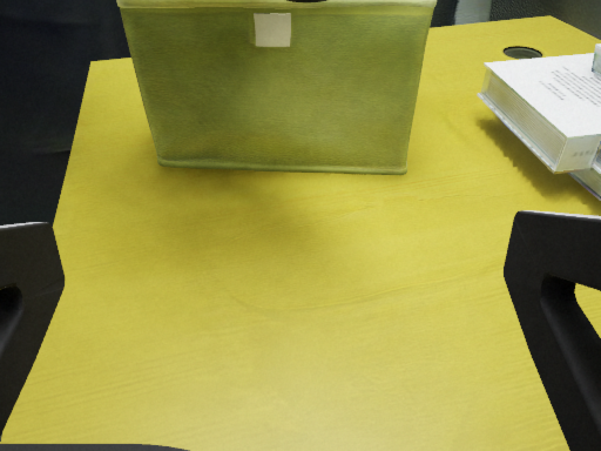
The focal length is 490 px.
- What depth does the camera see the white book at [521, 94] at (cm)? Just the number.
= 47.8
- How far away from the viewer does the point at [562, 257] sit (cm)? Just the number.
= 7.6
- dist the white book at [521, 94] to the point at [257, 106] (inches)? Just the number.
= 10.1
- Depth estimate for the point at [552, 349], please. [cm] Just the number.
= 8.0
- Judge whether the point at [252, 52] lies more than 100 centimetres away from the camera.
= No.
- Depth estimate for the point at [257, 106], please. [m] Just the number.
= 0.458
